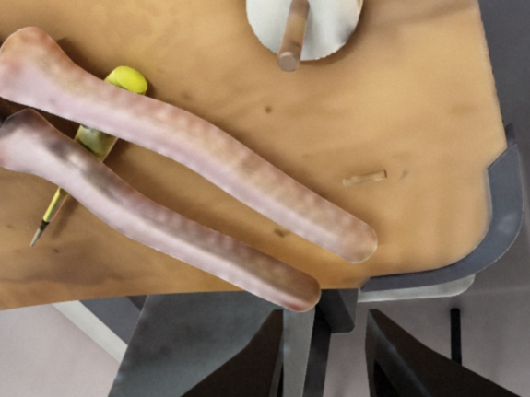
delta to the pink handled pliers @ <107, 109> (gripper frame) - 6.6 centimetres left; 5.2 centimetres up; 4.1 centimetres forward.
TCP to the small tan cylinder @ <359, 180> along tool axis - 6.3 centimetres.
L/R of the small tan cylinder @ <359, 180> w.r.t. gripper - Right.
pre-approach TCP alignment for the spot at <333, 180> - 0.7 centimetres right; 1.6 centimetres up.
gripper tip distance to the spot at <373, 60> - 8.3 centimetres.
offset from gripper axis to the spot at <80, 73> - 7.5 centimetres left; 6.1 centimetres up.
